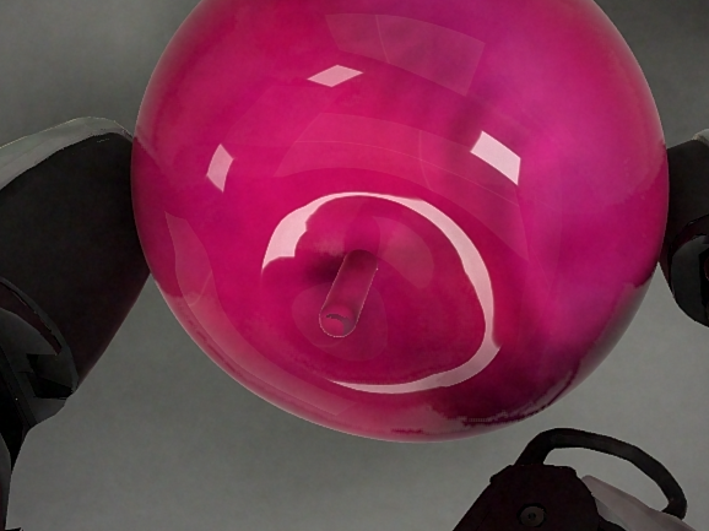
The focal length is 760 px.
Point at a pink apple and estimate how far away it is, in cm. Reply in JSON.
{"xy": [373, 267], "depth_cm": 9.3}
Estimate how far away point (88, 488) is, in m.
0.22
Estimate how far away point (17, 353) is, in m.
0.09
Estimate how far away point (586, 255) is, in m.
0.09
